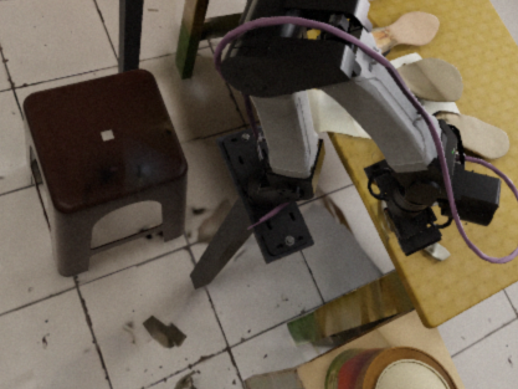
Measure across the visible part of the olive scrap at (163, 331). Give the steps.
Real size ~ 11.2 cm
Endpoints: (147, 318), (181, 345)
Size in pixels = sqrt((181 - 147)**2 + (345 - 318)**2) = 43 px
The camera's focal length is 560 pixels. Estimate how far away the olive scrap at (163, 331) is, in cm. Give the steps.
Depth = focal length * real size / size in pixels = 560 * 11.2 / 43 = 145.9 cm
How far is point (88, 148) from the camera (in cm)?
112.4
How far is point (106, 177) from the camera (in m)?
1.112
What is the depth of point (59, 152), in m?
1.102
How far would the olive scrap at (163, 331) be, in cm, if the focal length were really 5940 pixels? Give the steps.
Depth = focal length * real size / size in pixels = 5940 * 11.2 / 43 = 1547.2 cm
